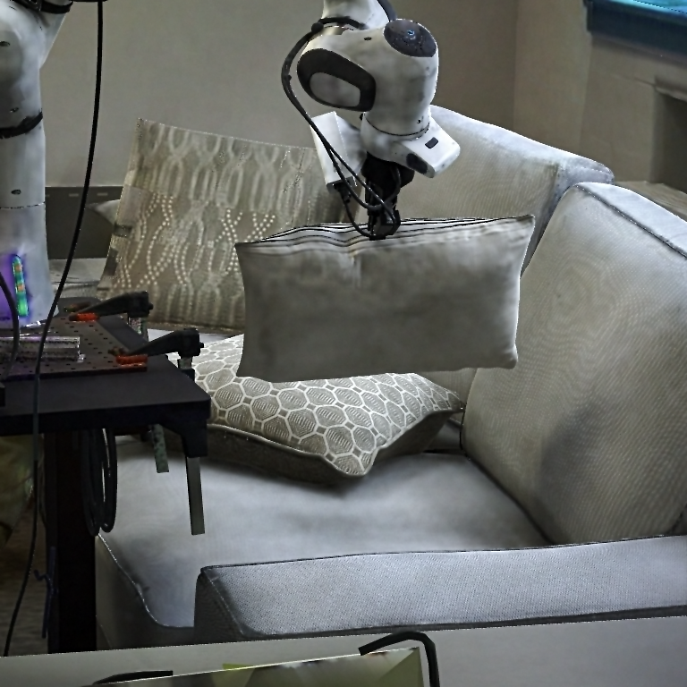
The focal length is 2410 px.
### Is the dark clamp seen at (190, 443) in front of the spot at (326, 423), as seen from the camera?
yes

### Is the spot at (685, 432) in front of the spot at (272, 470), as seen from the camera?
yes

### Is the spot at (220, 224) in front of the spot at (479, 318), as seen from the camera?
no

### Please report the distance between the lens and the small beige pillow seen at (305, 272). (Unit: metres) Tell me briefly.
Looks like 3.28 metres.

